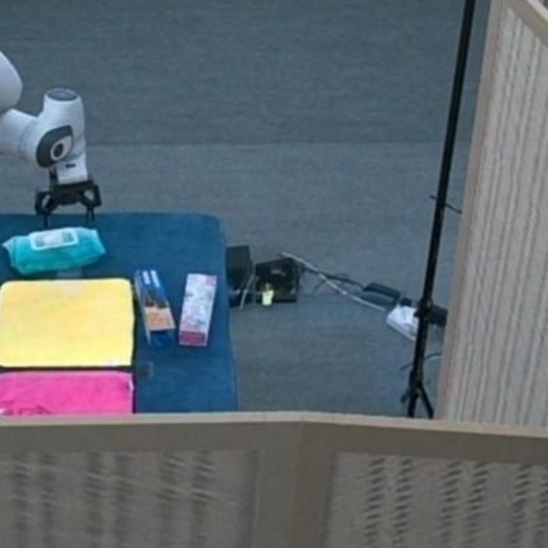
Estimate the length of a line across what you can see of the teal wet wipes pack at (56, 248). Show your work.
True size ≈ 20.4 cm
Edge pixels: (9, 256), (100, 242)
Apparent size = √((100 - 9)² + (256 - 242)²) = 92 px
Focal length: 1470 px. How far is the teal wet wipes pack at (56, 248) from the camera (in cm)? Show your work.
Depth = focal length × true size / apparent size = 1470 × 20.4 / 92 = 326.0 cm
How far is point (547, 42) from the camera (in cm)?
203.7
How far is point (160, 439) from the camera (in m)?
1.39
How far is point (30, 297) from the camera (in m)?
3.11
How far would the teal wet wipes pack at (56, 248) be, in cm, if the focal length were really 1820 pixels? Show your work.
Depth = focal length × true size / apparent size = 1820 × 20.4 / 92 = 403.6 cm
